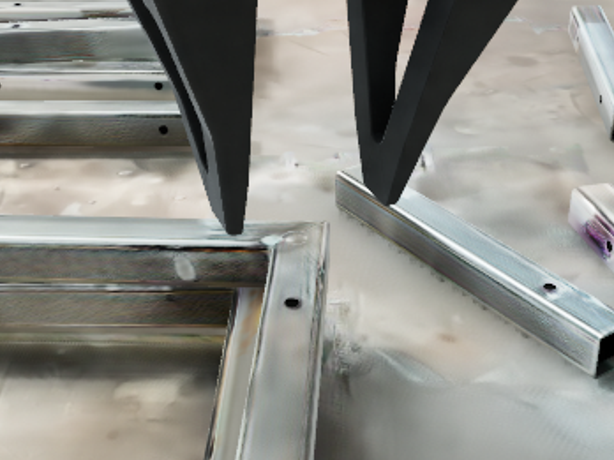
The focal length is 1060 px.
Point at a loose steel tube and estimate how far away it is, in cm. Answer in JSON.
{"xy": [593, 351], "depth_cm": 29.5}
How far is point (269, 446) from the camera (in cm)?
22.3
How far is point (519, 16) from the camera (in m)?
0.56
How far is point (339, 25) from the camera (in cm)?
55.7
